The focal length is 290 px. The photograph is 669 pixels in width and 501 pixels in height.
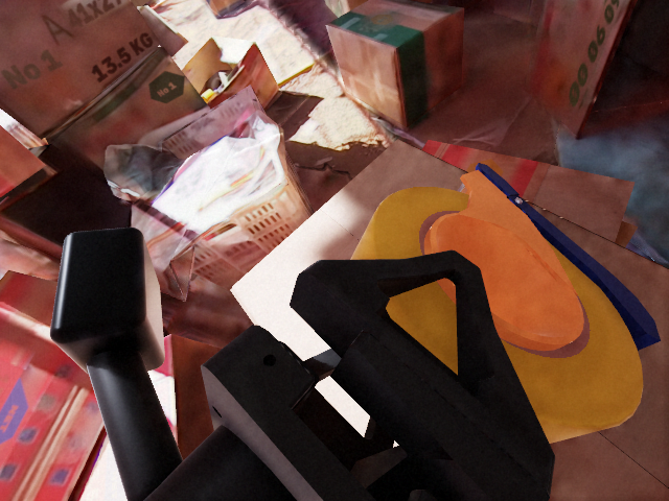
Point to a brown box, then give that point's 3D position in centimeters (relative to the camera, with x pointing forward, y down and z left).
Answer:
(378, 62), at (94.3, -61.5, -14.5)

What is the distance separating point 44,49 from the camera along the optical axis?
674 mm

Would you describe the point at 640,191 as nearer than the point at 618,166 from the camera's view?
Yes

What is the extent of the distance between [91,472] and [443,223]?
685 mm

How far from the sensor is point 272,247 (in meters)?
0.786

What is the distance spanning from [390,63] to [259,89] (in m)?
0.744

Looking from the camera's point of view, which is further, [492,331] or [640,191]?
[640,191]

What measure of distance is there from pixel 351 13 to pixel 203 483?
54.02 inches

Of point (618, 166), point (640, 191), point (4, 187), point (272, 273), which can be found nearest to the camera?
point (272, 273)

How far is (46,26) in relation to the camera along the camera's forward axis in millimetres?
662

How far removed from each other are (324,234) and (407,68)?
0.825 m

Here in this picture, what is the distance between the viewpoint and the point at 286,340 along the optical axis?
0.902ft

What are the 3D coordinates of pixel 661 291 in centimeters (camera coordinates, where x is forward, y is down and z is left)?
(21.4, 3.1, -24.2)

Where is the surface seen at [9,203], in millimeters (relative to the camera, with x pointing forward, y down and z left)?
(619, -102, 694)

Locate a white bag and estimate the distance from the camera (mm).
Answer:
(255, 150), 690 mm

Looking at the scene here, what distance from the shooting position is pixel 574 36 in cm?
70.3

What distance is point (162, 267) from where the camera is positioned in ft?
2.182

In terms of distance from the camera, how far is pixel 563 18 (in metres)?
0.716

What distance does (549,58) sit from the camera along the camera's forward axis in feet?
2.657
